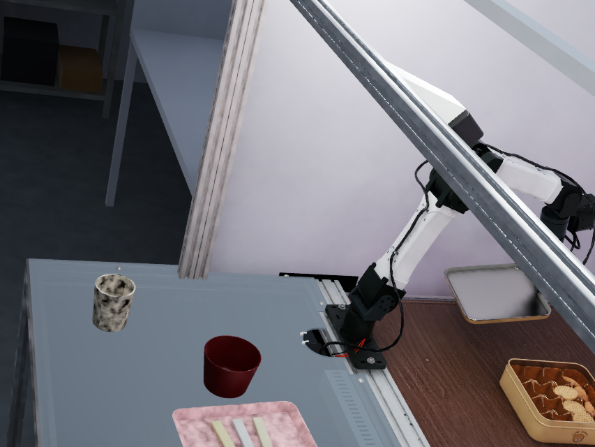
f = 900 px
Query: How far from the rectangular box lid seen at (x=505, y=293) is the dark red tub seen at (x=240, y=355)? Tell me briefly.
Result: Roughly 0.64 m in a straight line.
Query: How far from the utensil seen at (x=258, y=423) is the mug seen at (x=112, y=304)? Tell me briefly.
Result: Roughly 0.35 m in a straight line.
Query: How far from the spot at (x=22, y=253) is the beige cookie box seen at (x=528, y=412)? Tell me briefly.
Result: Roughly 2.05 m in a straight line.
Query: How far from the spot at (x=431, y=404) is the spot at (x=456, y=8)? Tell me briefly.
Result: Roughly 0.77 m in a straight line.
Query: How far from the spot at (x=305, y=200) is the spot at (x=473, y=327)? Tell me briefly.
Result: Roughly 0.48 m in a straight line.
